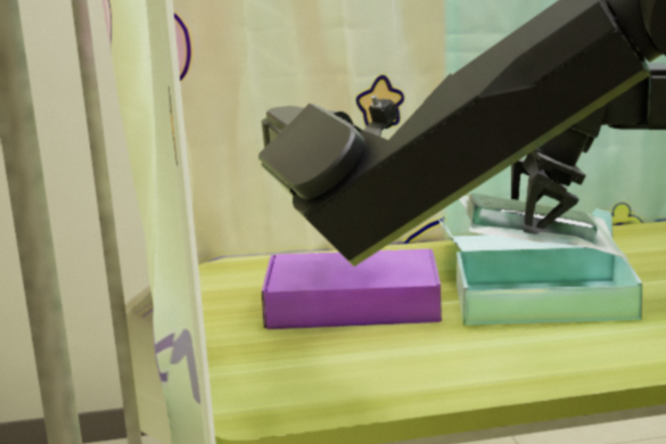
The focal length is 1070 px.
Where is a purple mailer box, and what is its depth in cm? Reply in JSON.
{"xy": [377, 286], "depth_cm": 134.2}
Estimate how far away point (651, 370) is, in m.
1.21
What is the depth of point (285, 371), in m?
1.22
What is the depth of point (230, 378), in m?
1.21
